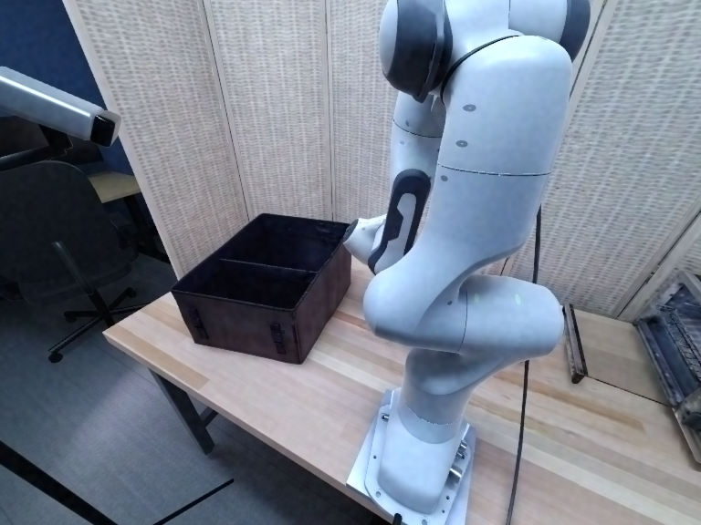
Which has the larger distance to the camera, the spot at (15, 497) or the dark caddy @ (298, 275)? The spot at (15, 497)
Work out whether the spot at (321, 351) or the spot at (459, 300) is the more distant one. The spot at (321, 351)
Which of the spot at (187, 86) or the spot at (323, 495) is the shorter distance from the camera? The spot at (187, 86)
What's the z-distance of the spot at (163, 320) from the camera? Around 86.4 cm
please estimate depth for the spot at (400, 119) Around 43.5 cm
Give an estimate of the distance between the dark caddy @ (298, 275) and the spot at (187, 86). Around 72.6 cm
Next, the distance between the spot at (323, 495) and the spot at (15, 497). Around 123.3 cm
